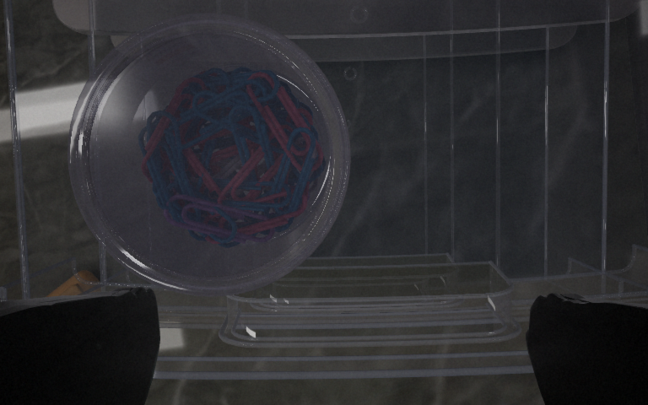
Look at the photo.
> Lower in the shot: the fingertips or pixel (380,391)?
pixel (380,391)
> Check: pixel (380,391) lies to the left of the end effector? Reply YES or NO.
NO
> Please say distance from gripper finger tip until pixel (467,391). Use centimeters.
25.5 centimetres
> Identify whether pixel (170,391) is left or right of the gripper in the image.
left
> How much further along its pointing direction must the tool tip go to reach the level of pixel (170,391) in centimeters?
12.6 centimetres
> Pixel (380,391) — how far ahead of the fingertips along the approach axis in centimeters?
12.6 centimetres
